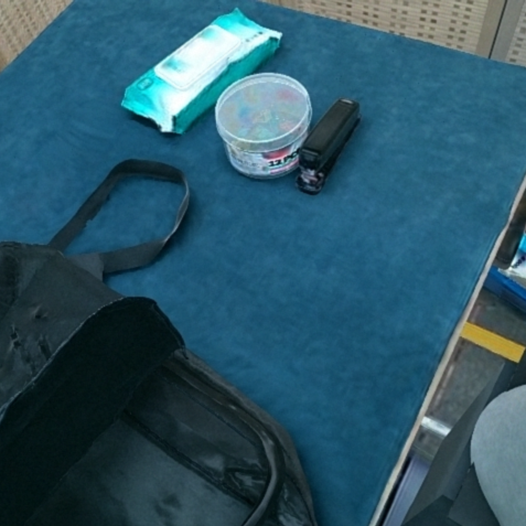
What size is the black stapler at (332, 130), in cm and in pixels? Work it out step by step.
Actual span ≈ 12.7 cm
Edge pixels: (298, 190), (351, 99)
Span in the image = √((351 - 298)² + (190 - 99)²) = 105 px
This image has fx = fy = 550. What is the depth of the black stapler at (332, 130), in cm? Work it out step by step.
Distance from the camera = focal length · actual span / span in the image = 550 · 12.7 / 105 = 66.5 cm
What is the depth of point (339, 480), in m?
0.476
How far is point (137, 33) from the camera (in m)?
0.816
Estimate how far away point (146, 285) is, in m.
0.600
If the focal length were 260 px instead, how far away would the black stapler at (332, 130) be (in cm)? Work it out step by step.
Distance from the camera = focal length · actual span / span in the image = 260 · 12.7 / 105 = 31.4 cm
